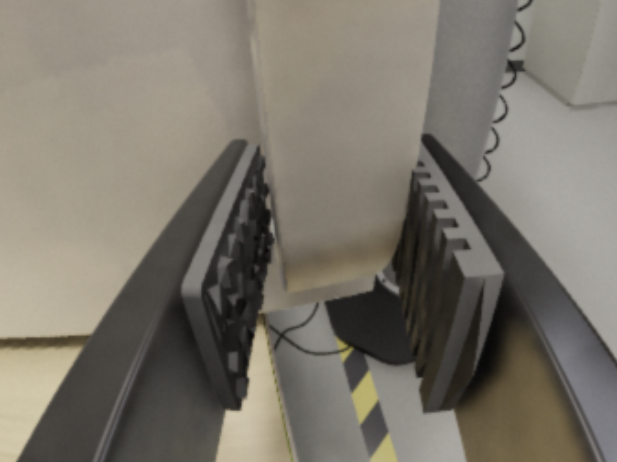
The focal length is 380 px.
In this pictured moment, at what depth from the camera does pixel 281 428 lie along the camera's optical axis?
0.121m

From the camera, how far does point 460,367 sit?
0.123 feet

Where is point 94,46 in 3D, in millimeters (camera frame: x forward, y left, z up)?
(59, 41, 34)

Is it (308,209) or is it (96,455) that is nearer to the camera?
(96,455)

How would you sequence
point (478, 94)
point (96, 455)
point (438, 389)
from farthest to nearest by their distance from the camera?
point (478, 94) → point (438, 389) → point (96, 455)

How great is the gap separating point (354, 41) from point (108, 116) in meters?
0.059

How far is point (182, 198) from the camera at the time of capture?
0.091 m

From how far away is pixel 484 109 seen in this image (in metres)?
0.551

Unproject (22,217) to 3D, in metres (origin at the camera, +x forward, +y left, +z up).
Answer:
(0.083, 0.078, 0.001)

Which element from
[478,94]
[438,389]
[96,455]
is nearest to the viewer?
[96,455]

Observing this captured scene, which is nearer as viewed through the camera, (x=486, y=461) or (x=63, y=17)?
(x=486, y=461)

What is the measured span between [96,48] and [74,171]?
32 mm

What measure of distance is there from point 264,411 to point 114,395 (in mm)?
115

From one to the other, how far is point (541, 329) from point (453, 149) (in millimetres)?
643

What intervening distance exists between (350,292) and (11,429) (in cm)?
15.5

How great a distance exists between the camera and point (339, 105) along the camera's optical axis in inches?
1.62

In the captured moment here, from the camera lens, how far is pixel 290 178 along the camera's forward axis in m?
0.048

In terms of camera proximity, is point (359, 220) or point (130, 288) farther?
point (359, 220)

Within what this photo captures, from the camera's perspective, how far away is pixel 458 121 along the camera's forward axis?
0.566m

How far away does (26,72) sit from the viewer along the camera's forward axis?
0.189 feet

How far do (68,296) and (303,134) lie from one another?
0.363 ft

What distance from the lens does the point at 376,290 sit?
97.0 cm

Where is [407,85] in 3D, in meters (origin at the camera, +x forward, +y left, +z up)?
(0.041, -0.012, 0.017)
